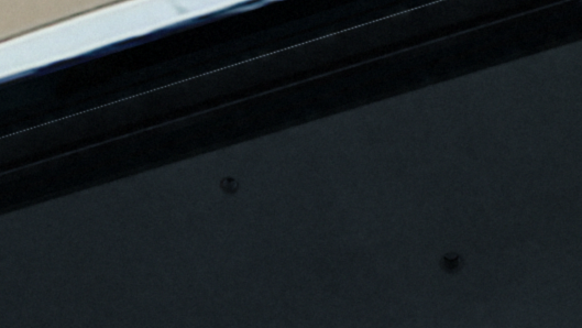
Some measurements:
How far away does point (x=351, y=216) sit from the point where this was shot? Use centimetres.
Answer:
about 64.6 cm
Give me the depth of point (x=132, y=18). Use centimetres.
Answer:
about 31.3 cm
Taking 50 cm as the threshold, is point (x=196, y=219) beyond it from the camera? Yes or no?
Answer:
yes
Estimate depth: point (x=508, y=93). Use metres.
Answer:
about 0.612 m
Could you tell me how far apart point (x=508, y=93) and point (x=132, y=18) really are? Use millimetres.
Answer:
about 332 mm
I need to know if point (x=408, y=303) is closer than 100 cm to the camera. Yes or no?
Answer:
yes
